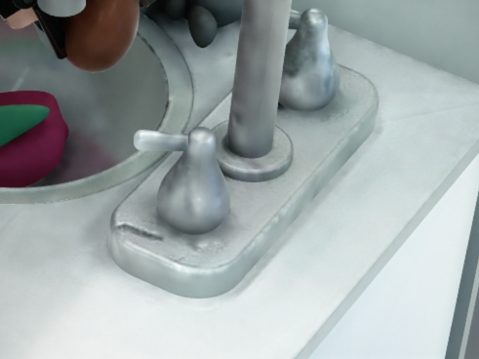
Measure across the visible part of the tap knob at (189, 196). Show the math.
Physical span ≈ 4.5 cm
Opposite edges: (172, 132), (199, 235)
Span in the image = √((199 - 172)² + (235 - 132)²) = 106 px
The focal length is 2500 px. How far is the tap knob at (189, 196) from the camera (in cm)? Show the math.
Depth = focal length · physical span / span in the image = 2500 · 4.5 / 106 = 106.1 cm
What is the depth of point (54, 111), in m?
1.12
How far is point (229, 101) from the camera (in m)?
1.08
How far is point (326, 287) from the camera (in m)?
1.02
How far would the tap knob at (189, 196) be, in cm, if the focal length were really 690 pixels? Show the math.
Depth = focal length · physical span / span in the image = 690 · 4.5 / 106 = 29.3 cm
